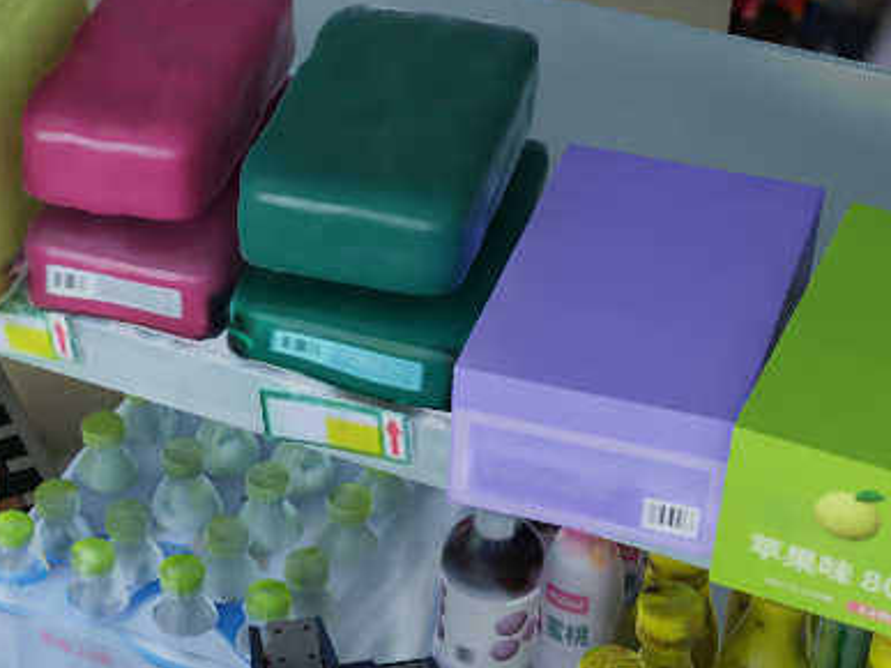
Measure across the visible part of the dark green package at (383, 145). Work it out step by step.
Physical size ≈ 15.1 cm
Edges: (267, 125), (512, 168)
Size in pixels = √((512 - 267)² + (168 - 125)²) = 249 px
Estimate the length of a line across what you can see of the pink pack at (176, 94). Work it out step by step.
Physical size ≈ 12.7 cm
Edges: (73, 36), (252, 138)
Size in pixels = √((252 - 73)² + (138 - 36)²) = 206 px
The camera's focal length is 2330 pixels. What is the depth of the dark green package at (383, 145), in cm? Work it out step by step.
Distance from the camera = focal length · physical size / size in pixels = 2330 · 15.1 / 249 = 141.3 cm
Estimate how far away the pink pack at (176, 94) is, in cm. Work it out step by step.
Distance from the camera = focal length · physical size / size in pixels = 2330 · 12.7 / 206 = 143.6 cm
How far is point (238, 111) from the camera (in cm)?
141.8
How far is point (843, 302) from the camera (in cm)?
124.6
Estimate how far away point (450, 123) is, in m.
1.364
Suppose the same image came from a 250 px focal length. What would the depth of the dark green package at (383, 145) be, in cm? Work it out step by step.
Distance from the camera = focal length · physical size / size in pixels = 250 · 15.1 / 249 = 15.2 cm
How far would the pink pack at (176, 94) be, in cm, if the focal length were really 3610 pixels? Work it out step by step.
Distance from the camera = focal length · physical size / size in pixels = 3610 · 12.7 / 206 = 222.6 cm
